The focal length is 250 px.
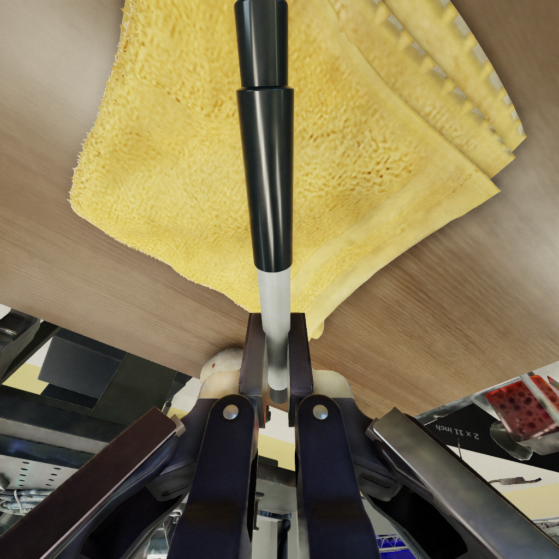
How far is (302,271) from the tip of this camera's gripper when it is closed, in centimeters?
6.0

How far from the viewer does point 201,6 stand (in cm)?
8.3

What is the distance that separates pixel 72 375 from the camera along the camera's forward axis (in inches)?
36.45

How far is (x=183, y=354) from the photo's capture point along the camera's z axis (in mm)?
246

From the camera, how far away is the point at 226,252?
5.66 inches

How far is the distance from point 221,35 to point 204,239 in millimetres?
84

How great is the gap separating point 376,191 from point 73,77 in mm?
153

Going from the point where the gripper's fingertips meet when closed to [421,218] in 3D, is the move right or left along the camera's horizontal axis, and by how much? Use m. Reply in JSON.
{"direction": "right", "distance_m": 0.082}

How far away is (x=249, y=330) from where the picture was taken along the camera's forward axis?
0.09 metres

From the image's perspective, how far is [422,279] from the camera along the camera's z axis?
180mm

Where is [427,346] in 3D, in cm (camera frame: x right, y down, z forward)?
(13.7, 6.2, 22.8)

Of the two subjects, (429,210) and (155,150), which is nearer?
(155,150)

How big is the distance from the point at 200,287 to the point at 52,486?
0.30 metres

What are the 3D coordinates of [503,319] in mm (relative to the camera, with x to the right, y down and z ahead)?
(185, 33, 203)

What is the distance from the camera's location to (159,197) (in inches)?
4.79

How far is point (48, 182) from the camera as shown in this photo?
145mm

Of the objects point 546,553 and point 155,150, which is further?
point 155,150

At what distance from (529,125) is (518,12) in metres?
0.05

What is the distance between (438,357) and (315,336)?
13.6 cm

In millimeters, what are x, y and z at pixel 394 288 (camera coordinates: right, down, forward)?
(87, 7, 186)

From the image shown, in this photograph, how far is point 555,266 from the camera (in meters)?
0.17

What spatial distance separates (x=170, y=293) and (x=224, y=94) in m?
0.14

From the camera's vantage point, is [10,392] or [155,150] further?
[10,392]

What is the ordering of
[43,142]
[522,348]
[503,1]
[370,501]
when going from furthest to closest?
[522,348] → [43,142] → [503,1] → [370,501]

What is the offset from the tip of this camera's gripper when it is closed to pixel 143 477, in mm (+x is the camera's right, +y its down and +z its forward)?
(-29, 21, -55)

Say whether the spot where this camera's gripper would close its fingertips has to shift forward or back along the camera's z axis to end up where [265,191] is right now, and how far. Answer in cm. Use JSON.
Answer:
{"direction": "back", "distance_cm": 5.2}

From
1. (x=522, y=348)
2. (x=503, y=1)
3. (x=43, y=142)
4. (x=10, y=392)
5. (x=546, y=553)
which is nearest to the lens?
(x=546, y=553)
